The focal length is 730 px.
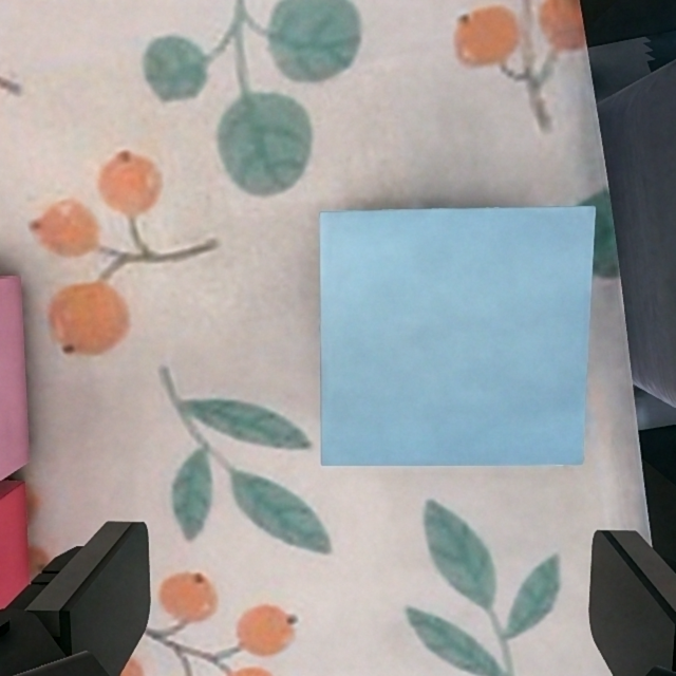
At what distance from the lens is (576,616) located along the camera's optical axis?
273mm

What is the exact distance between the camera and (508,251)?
18.9 cm

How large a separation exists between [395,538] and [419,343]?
0.11 metres

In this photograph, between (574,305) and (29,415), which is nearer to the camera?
(574,305)

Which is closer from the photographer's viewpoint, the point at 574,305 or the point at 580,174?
the point at 574,305

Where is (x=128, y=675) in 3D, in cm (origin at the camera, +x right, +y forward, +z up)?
(-8.2, 28.6, -13.2)

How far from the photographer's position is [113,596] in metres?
0.12

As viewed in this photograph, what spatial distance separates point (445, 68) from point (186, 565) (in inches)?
8.00

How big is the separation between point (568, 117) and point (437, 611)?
0.604ft

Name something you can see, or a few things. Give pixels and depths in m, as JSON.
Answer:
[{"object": "blue cube", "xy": [466, 303], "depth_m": 0.191}]

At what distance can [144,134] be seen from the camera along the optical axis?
0.838 ft

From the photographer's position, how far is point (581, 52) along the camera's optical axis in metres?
0.25

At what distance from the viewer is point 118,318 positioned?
266mm

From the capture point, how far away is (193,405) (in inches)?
10.62

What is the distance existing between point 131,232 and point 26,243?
38mm

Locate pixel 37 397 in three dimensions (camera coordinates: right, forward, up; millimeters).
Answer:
(-111, 272, -22)

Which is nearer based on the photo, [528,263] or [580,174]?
[528,263]

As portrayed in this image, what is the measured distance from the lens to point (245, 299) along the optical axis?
26.3 centimetres
